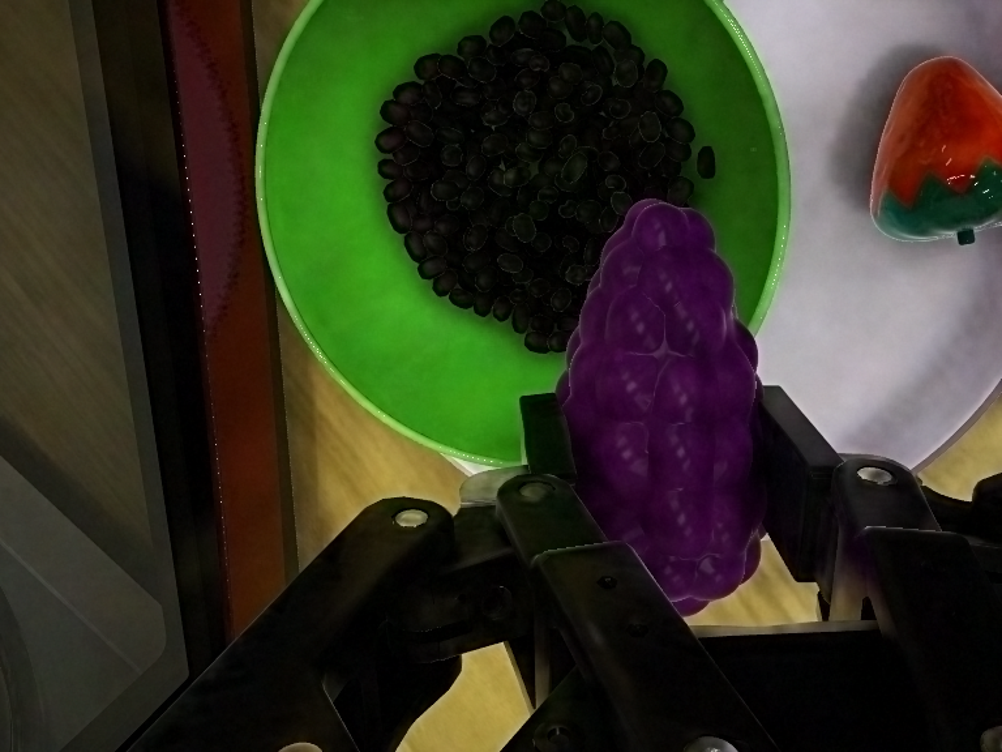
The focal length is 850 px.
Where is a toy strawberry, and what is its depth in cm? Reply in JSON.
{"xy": [943, 162], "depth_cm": 23.2}
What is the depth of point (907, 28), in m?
0.259
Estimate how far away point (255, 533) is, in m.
0.337
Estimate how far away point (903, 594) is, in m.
0.094
